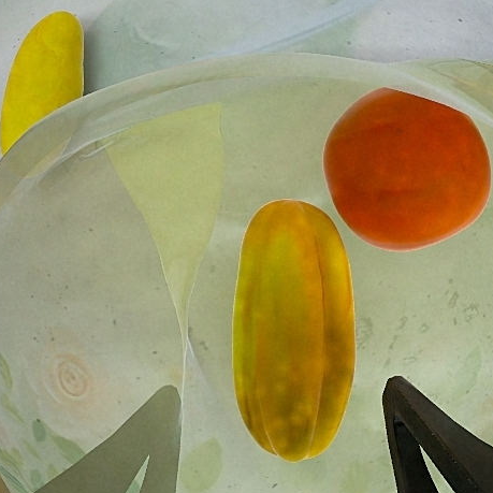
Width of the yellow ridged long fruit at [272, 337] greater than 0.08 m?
Nope
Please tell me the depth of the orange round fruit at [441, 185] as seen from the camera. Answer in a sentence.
Relative to the camera, the orange round fruit at [441, 185] sits at a depth of 8.4 cm.
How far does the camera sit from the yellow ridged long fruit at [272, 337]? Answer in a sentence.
In this image, the depth of the yellow ridged long fruit at [272, 337] is roughly 10.1 cm.
